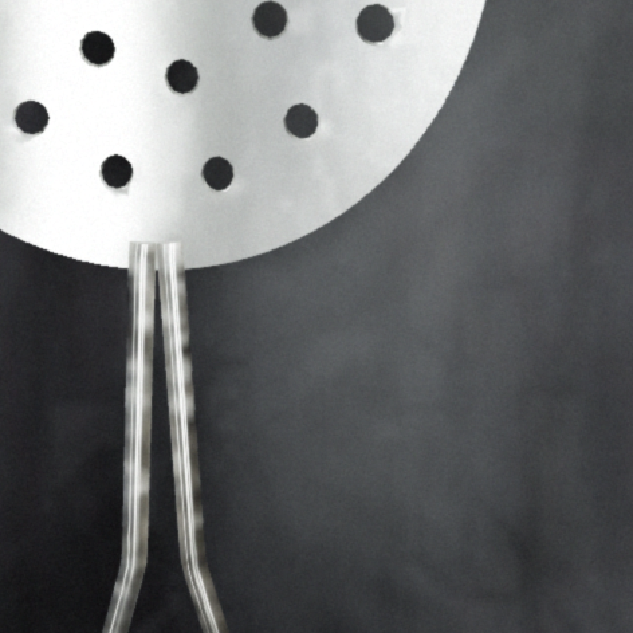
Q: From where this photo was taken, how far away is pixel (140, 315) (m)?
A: The camera sees pixel (140, 315) at a depth of 0.060 m.
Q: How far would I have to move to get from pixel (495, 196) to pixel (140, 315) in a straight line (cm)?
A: Going straight from pixel (495, 196) to pixel (140, 315) covers 6.3 cm.
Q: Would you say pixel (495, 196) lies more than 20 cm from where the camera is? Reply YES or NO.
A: NO
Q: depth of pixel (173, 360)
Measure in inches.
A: From the viewpoint of this photo, pixel (173, 360) is 2.4 in away.
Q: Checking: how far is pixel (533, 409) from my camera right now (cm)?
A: The distance between the lens and pixel (533, 409) is 11.0 cm.
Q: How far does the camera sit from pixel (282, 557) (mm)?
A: In camera coordinates, pixel (282, 557) has a depth of 118 mm.
